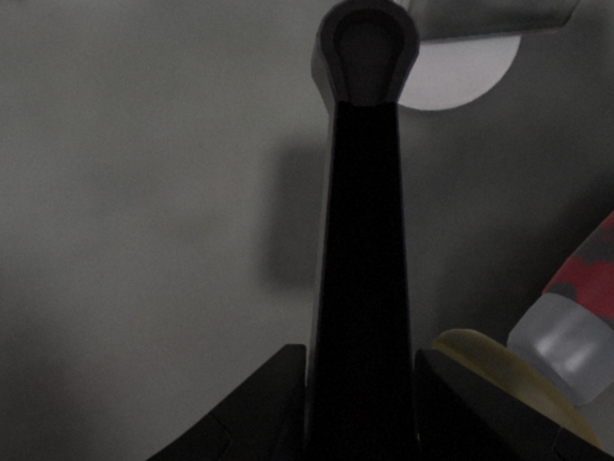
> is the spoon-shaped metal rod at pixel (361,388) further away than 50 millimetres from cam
Yes
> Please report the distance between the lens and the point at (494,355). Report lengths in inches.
About 7.2 inches
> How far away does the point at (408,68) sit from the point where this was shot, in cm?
About 10.0 centimetres
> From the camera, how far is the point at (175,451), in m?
About 0.063 metres
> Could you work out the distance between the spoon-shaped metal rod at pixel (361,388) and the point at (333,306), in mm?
About 17 millimetres
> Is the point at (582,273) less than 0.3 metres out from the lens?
Yes
